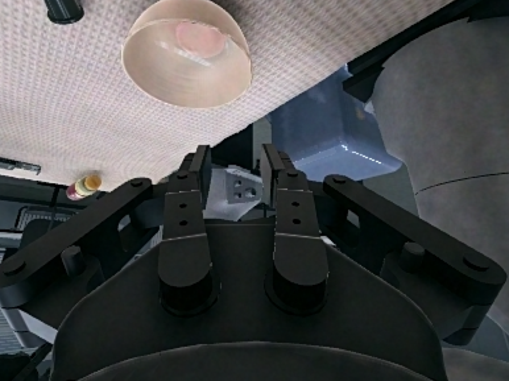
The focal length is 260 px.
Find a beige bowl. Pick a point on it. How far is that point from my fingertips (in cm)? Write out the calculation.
Where the fingertips would meet: at (236, 163), depth ≈ 15.3 cm
Beige bowl: at (224, 73), depth ≈ 27.9 cm
Ahead = object depth - fingertip depth = 27.9 - 15.3 = 12.6 cm
Right of the fingertips ≈ -0.9 cm
Down from the fingertips ≈ -9.5 cm
Total distance = sqrt(ahead^2 + right^2 + down^2) = sqrt(12.6^2 + (-0.9)^2 + (-9.5)^2) = 15.8 cm
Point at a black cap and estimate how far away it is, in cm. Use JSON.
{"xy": [59, 1], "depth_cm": 21.0}
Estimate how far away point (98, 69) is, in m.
0.319
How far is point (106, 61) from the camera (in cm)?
30.5
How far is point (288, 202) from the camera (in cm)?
8.5
